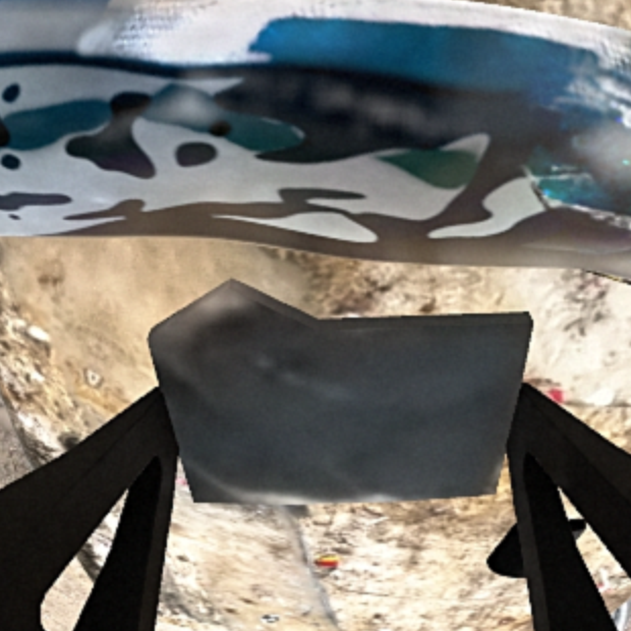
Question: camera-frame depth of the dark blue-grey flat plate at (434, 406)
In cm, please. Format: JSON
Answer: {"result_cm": 10.9}

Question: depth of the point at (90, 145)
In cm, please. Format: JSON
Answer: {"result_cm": 12.4}

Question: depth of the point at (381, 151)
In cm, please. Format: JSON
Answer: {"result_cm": 12.0}

